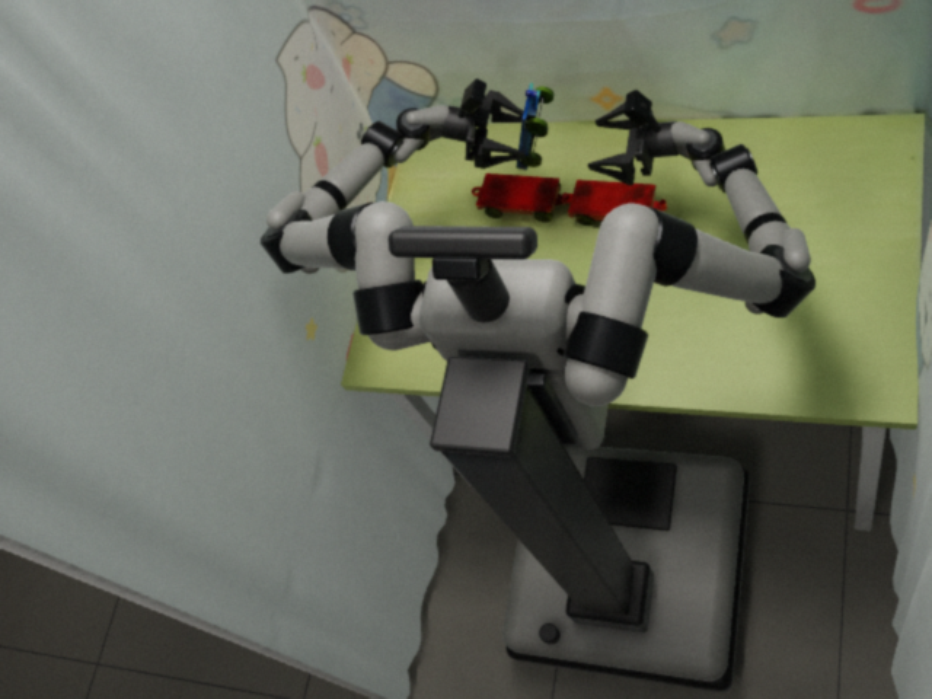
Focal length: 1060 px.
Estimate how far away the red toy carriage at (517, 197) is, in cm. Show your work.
True span ≈ 18.0 cm
Opposite edges: (471, 194), (561, 201)
Span in pixels = √((561 − 471)² + (201 − 194)²) = 90 px
Distance from the camera = focal length × true span / span in pixels = 1060 × 18.0 / 90 = 212.0 cm
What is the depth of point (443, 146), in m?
2.183
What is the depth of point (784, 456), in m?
2.449
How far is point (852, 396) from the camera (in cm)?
170.8
